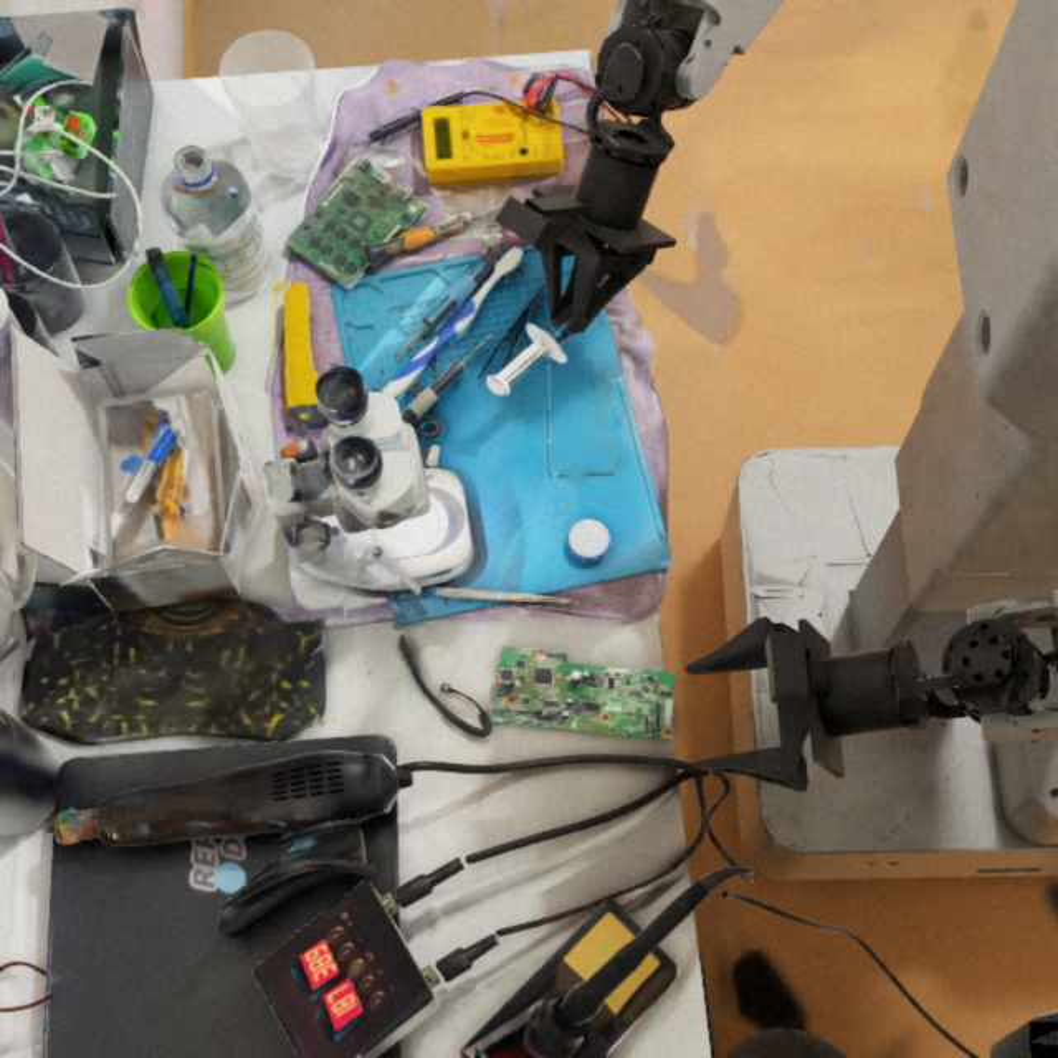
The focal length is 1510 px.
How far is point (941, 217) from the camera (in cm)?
228.2
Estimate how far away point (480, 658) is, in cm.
121.7
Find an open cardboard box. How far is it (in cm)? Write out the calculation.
Position in the image: (45, 471)
Edge pixels: (134, 330), (142, 608)
Size in the image = sqrt((142 - 134)^2 + (608 - 330)^2) = 278 px
Real size: about 22.0 cm
Depth = focal length * real size / size in the image = 1510 * 22.0 / 278 = 119.5 cm
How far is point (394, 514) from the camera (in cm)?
108.3
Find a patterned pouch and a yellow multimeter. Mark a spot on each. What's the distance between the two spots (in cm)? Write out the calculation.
Patterned pouch: at (204, 693), depth: about 120.1 cm
Yellow multimeter: at (458, 161), depth: about 135.7 cm
Difference across the image: about 50.0 cm
Depth difference = 135.7 - 120.1 = 15.6 cm
Straight-line distance = sqrt(difference across the image^2 + depth difference^2) = sqrt(50.0^2 + 15.6^2) = 52.4 cm
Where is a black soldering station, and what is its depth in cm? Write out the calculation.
Position in the image: (341, 971)
Edge pixels: (286, 1034), (404, 942)
Size in the image = sqrt((404 - 286)^2 + (1034 - 942)^2) = 150 px
Real size: about 9.9 cm
Depth = focal length * real size / size in the image = 1510 * 9.9 / 150 = 99.7 cm
